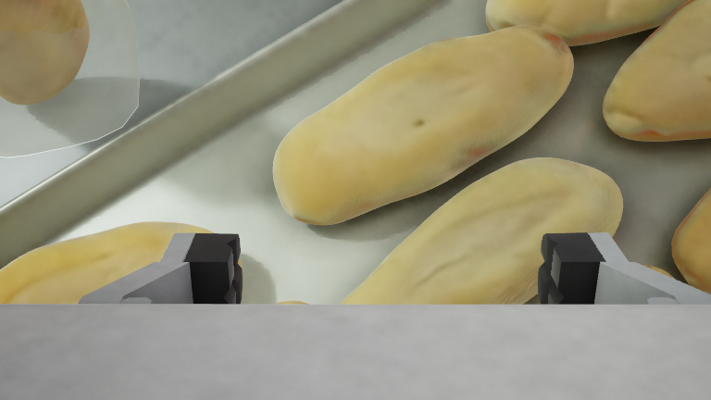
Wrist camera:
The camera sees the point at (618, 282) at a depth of 162mm.
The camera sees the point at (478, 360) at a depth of 118mm.
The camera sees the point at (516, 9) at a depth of 384mm.
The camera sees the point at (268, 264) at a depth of 383mm.
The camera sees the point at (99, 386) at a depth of 112mm.
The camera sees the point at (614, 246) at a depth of 172mm.
